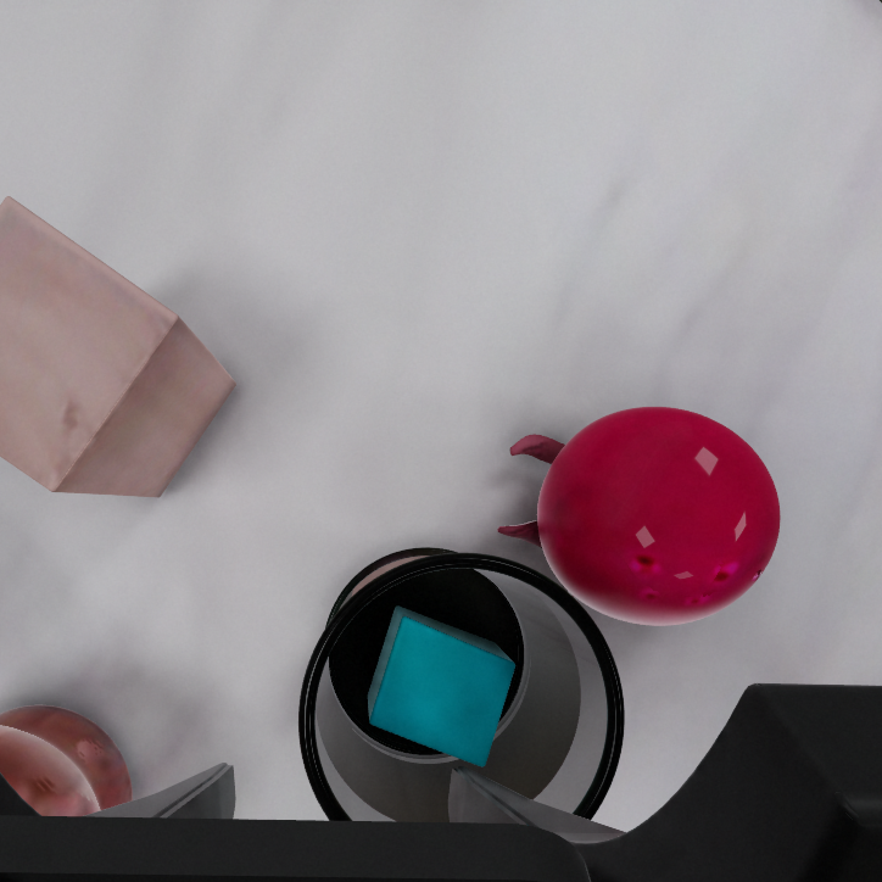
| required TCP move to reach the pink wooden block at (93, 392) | 70 mm to the left, then 54 mm up, then 83 mm forward. |
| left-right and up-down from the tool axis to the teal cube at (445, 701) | 34 mm to the right, then 62 mm down. |
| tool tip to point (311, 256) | 221 mm. |
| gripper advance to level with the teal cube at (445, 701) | 84 mm. |
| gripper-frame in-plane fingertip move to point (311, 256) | 16 mm to the left, then 66 mm up. |
